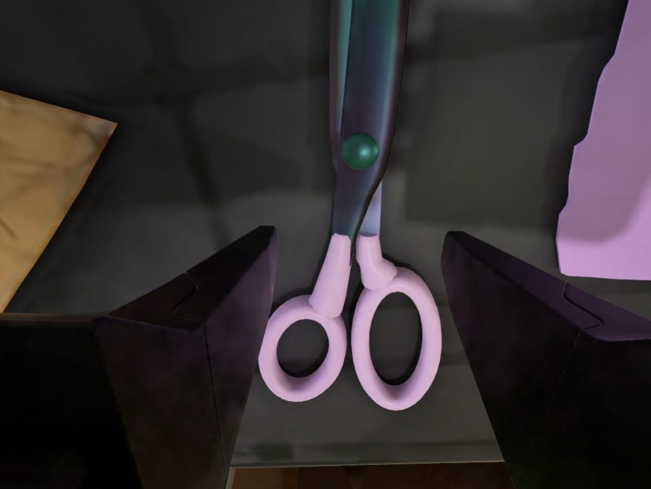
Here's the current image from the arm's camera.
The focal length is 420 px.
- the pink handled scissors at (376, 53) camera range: 11.0 centimetres
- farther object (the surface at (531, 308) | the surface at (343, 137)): The surface at (343, 137)
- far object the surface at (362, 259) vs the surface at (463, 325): The surface at (362, 259)
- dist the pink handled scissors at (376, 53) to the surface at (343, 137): 2.4 centimetres
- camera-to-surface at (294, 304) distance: 15.4 centimetres
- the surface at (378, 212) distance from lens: 13.5 centimetres
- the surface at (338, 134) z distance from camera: 12.3 centimetres
